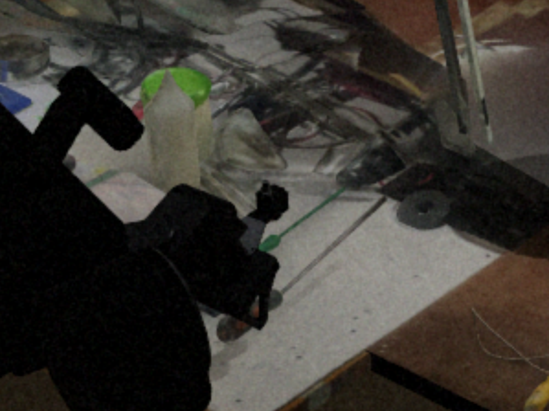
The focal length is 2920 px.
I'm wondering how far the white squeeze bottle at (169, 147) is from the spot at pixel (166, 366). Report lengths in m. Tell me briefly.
Close to 1.06 m.

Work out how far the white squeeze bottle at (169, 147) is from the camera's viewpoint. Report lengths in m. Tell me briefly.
Maybe 3.36 m.

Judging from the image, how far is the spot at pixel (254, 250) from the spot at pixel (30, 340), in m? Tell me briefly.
0.63 m

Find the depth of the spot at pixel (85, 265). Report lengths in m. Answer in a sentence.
It's about 2.39 m away.

